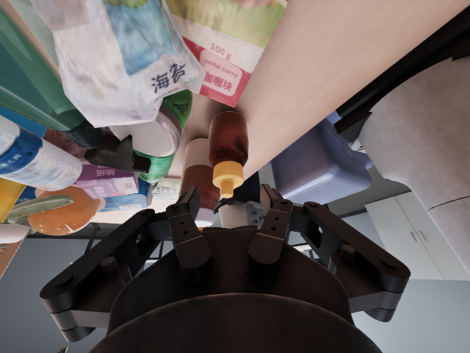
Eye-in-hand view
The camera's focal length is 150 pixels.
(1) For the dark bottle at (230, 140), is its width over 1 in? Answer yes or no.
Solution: Yes.
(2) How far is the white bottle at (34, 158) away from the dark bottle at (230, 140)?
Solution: About 7.6 in apart.
